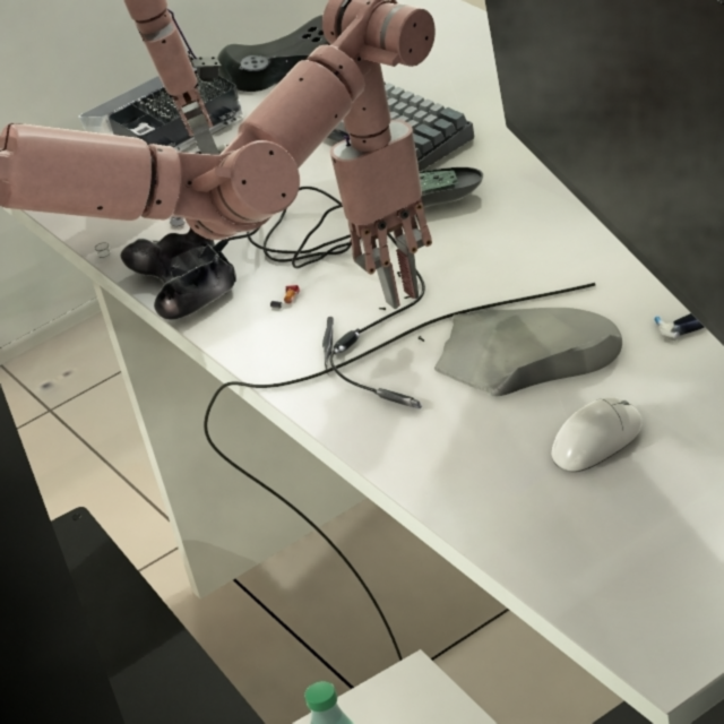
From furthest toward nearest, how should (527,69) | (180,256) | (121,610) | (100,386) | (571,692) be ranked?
(100,386)
(571,692)
(121,610)
(180,256)
(527,69)

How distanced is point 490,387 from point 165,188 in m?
0.50

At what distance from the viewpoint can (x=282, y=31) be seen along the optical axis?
379.4 cm

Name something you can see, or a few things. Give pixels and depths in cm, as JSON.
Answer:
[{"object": "white mouse", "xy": [578, 439], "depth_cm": 198.1}, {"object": "black game controller", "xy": [183, 289], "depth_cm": 231.1}, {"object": "grey curved shell", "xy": [474, 344], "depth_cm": 218.0}, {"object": "black cable", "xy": [320, 222], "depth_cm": 233.7}]

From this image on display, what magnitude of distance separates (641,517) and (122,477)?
1616 mm

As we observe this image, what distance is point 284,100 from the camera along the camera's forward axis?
188.7 centimetres

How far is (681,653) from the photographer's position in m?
1.77

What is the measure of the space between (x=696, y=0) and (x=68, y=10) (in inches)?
82.53

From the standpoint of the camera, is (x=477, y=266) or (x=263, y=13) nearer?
(x=477, y=266)

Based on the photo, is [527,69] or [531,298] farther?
[531,298]

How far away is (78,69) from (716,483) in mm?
1951

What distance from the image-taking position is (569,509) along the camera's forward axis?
6.378 ft

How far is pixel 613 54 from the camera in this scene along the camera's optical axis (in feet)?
5.96

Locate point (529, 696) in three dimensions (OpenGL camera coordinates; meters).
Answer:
(0.234, -0.465, -2.816)

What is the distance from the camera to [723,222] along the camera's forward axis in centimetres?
171.3

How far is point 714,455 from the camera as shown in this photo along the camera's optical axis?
1.97 meters

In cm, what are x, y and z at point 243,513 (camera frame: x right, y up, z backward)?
(-18.0, -23.0, -308.5)

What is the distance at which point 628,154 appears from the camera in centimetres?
187.2
